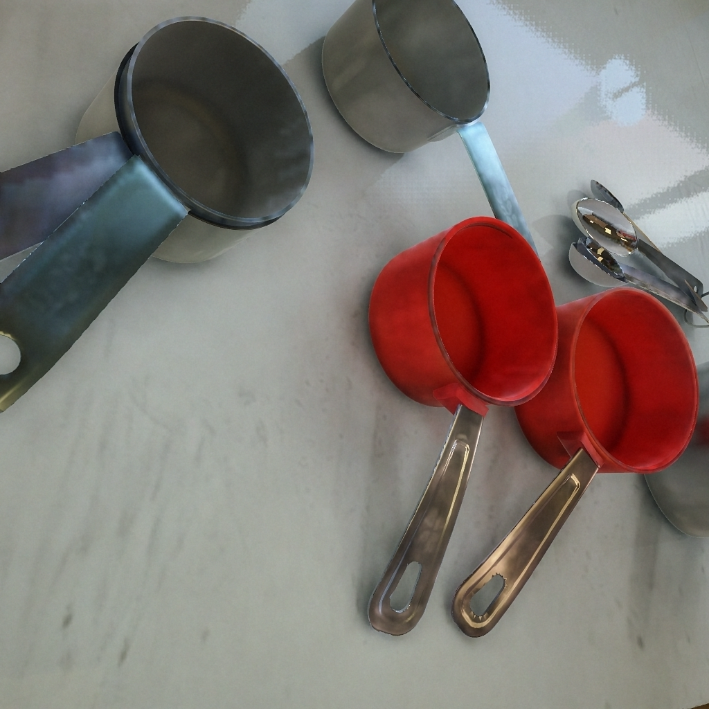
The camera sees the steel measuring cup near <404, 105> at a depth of 0.265 metres.
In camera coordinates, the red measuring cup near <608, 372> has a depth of 0.336 metres.
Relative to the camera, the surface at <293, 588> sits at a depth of 0.216 metres.
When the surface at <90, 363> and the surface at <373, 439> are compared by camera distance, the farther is the surface at <373, 439>.
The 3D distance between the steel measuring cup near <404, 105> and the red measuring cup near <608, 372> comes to 0.151 metres.
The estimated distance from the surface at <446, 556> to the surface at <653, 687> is 0.133 metres.
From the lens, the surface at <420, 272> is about 0.242 metres away.
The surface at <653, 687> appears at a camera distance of 0.320 metres.
